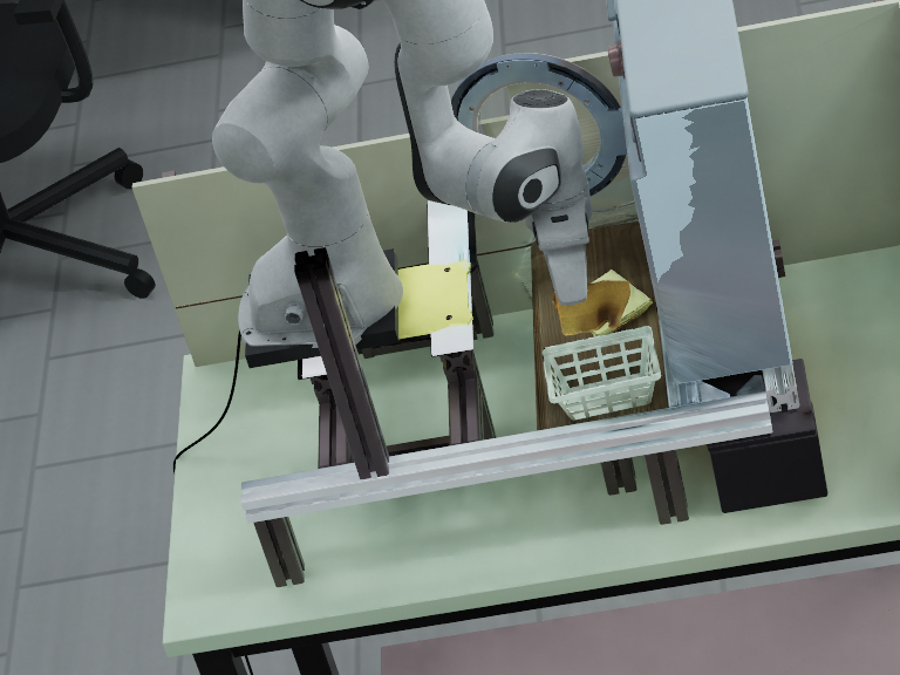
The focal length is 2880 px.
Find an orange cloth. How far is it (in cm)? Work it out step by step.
Location: (606, 305)
Edge pixels: (558, 312), (627, 301)
Apparent span = sqrt((627 - 558)**2 + (312 - 301)**2) = 70 px
Physical span ~ 9.2 cm
Distance = focal length * physical span / apparent span = 2880 * 9.2 / 70 = 378.5 cm
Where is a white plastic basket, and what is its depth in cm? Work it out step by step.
Location: (633, 386)
Edge pixels: (547, 386), (658, 363)
Apparent span = sqrt((658 - 547)**2 + (386 - 363)**2) = 113 px
Physical span ~ 14.7 cm
Distance = focal length * physical span / apparent span = 2880 * 14.7 / 113 = 374.7 cm
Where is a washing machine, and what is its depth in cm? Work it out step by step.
Location: (665, 53)
Edge pixels: (633, 194), (760, 173)
Apparent span = sqrt((760 - 633)**2 + (194 - 173)**2) = 129 px
Physical span ~ 15.5 cm
Distance = focal length * physical span / apparent span = 2880 * 15.5 / 129 = 346.0 cm
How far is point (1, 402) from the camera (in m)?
5.420
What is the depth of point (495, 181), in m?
3.517
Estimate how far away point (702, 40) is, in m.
3.509
